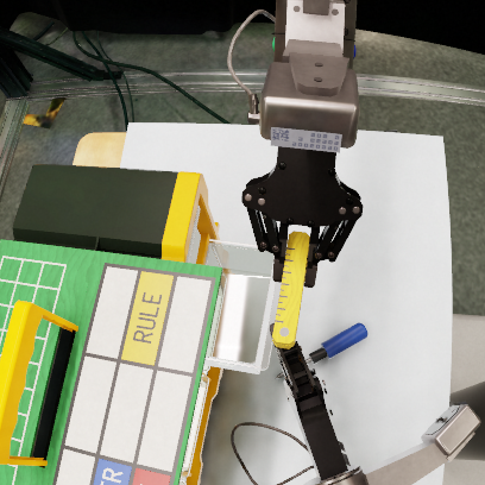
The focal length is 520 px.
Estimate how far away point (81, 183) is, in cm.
42.7
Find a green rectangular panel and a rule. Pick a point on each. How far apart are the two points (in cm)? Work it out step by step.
Green rectangular panel: pixel (118, 296), depth ≈ 38.4 cm
Rule: pixel (290, 314), depth ≈ 38.5 cm
Gap in the image plane ≈ 13.0 cm
Depth gap = 38.5 − 38.4 = 0.1 cm
Straight-line distance = √(gap in the image plane² + depth gap²) = √(13.0² + 0.1²) = 13.0 cm
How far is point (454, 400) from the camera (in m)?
0.769
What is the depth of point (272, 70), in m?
0.241
